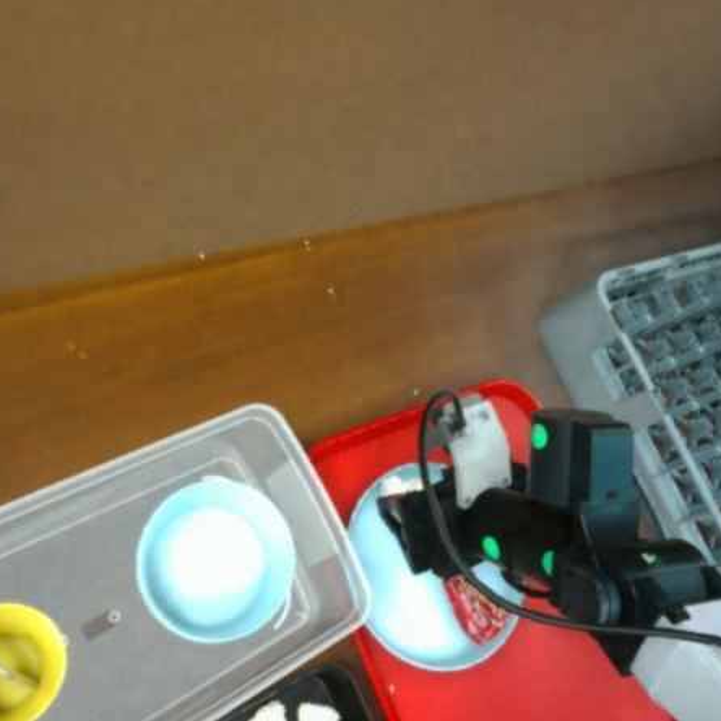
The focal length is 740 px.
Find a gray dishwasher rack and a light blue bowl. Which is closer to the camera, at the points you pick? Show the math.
Gray dishwasher rack: pixel (572, 341), depth ≈ 83.4 cm
Light blue bowl: pixel (237, 549), depth ≈ 61.3 cm
Comparison: 61.3 < 83.4
Closer to the camera: light blue bowl
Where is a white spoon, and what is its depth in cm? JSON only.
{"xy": [8, 673], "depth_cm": 48.7}
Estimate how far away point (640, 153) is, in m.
1.001
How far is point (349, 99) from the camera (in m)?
0.590
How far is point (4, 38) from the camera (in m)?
0.398
